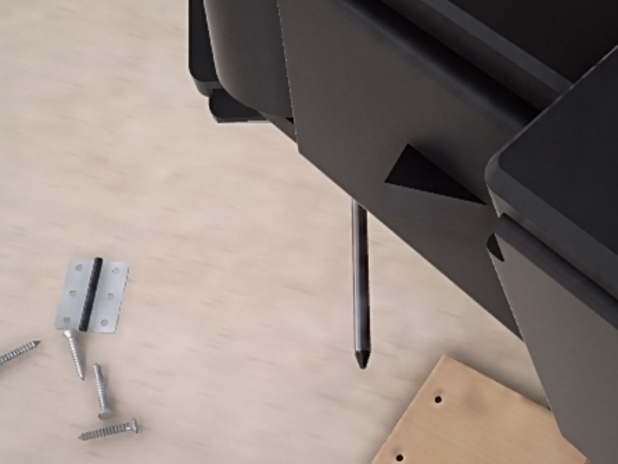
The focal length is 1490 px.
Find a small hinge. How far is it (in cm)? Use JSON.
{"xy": [85, 319], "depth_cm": 70.1}
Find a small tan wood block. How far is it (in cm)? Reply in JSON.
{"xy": [484, 439], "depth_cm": 64.6}
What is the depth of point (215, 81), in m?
0.500
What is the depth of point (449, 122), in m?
0.306
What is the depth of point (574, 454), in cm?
63.8
